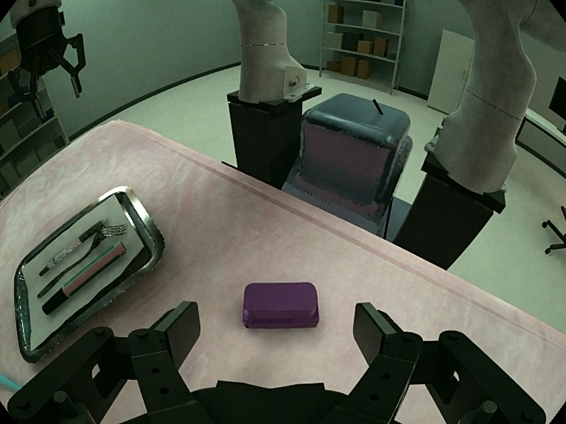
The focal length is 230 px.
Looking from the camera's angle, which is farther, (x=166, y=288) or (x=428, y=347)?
(x=166, y=288)

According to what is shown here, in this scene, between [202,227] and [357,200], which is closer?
[202,227]

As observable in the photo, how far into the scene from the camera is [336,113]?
42.7cm

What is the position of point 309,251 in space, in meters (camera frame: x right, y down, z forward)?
(0.028, 0.042, 0.245)

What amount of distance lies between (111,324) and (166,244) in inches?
4.54

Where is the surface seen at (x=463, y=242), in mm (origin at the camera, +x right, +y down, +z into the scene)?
(342, 58, 352)

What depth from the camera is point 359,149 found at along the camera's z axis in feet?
1.347

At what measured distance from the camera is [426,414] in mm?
119

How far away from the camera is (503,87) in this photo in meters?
0.185

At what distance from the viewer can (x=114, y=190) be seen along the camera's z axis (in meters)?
0.295

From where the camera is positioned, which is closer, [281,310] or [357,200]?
[281,310]

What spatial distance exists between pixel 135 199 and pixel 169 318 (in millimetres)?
251

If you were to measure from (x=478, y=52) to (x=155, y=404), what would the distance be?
446mm

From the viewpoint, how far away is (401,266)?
0.231m

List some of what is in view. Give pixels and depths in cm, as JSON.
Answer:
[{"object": "fork", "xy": [98, 240], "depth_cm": 22.8}, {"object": "purple block", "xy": [287, 313], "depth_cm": 16.6}]

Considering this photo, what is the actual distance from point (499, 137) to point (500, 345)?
0.283 m

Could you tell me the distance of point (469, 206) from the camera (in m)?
0.310

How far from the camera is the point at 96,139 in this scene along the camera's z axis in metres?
0.481
